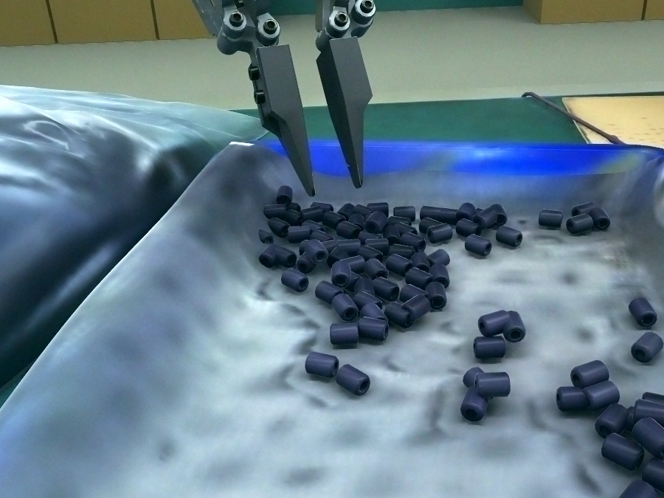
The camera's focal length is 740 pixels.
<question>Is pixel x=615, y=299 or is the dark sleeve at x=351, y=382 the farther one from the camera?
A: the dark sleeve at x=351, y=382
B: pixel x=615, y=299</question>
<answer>B: pixel x=615, y=299</answer>
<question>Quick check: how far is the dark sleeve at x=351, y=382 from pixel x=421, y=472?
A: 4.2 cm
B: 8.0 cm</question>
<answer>A: 4.2 cm</answer>
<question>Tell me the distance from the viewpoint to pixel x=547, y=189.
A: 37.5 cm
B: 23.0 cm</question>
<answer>A: 37.5 cm</answer>
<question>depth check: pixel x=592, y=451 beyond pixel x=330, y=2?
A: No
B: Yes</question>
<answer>A: No</answer>
